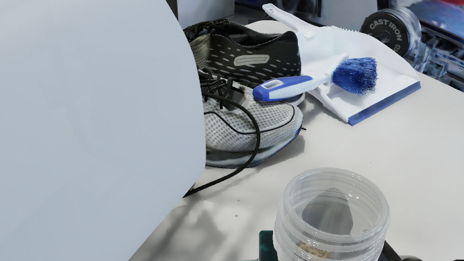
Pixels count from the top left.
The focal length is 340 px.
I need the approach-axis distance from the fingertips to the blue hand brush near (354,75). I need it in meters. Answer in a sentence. The forward offset of the blue hand brush near (354,75) from the gripper's fingertips along the gripper's pointing direction is 0.341 m.
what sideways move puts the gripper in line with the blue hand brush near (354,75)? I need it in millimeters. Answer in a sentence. Lining my fingers up with the blue hand brush near (354,75) takes a sideways move of 118 mm right.
